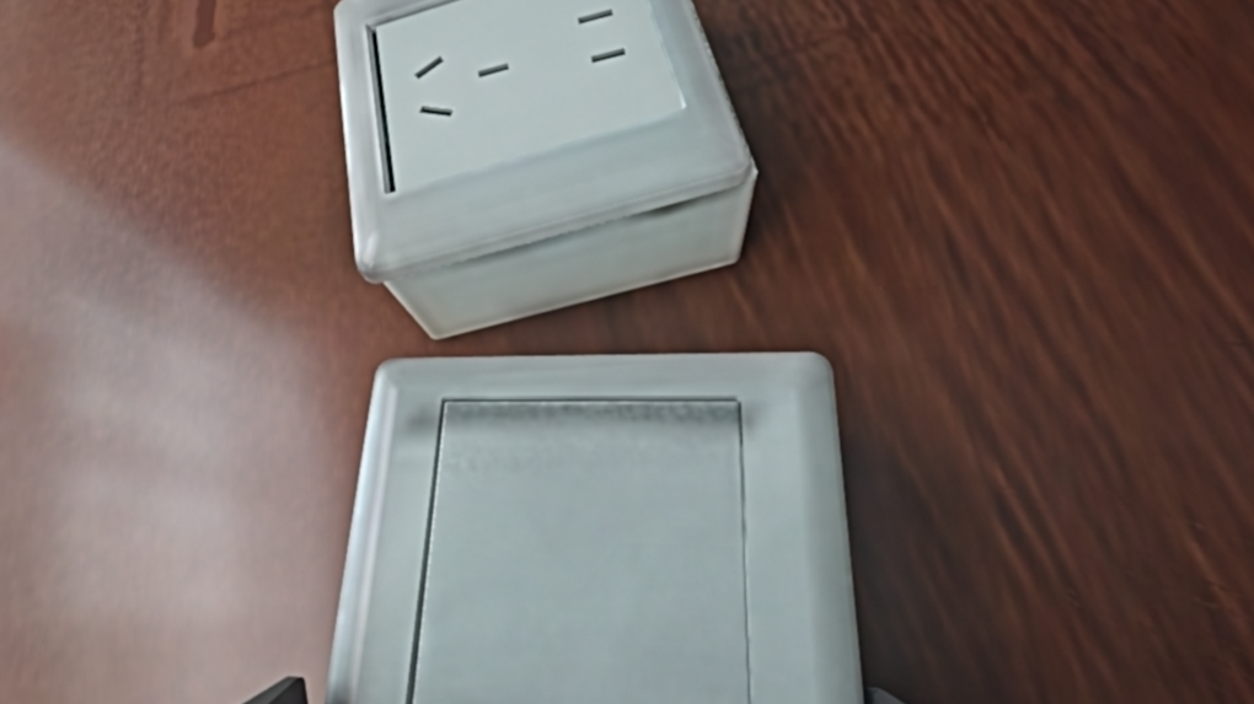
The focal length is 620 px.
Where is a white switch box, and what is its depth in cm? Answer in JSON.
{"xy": [583, 582], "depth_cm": 10.2}
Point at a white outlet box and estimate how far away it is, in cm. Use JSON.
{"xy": [544, 44], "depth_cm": 14.5}
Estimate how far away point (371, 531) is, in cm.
11.2
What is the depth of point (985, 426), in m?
0.139
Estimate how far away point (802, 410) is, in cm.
10.5
